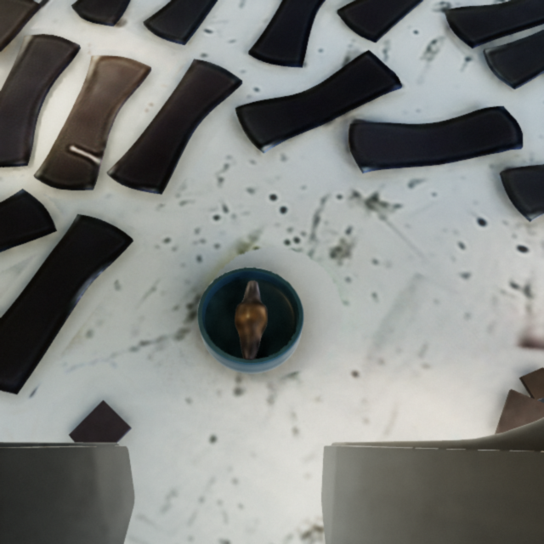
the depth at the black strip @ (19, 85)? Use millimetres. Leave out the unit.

214

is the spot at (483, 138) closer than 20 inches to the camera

Yes

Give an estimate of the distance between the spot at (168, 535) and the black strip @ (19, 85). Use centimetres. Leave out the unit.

16.3

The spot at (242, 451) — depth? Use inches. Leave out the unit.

6.5

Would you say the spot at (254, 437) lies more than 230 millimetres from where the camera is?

No

